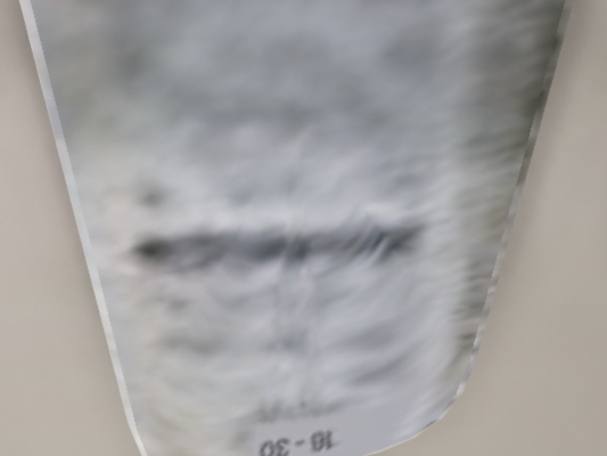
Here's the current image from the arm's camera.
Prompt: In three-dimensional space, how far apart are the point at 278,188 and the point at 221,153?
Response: 9 mm

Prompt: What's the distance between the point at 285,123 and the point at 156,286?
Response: 32 mm

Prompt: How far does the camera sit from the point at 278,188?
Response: 98 mm

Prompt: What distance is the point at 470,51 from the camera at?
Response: 87 mm

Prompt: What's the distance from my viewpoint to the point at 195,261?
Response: 105 mm

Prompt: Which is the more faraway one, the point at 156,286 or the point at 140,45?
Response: the point at 156,286

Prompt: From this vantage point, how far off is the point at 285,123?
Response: 92 mm

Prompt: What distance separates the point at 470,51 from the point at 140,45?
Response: 37 mm

